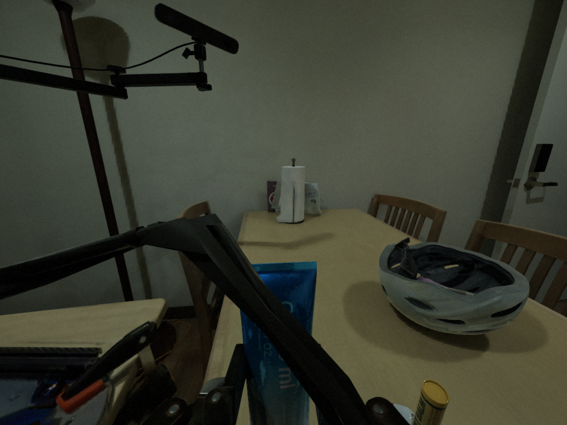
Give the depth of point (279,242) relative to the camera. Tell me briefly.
Close to 852 mm.
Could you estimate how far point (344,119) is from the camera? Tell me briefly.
Looks like 1265 mm.
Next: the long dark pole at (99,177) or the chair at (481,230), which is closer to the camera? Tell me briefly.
The chair is closer.
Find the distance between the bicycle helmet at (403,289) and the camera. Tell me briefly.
Approximately 391 mm.
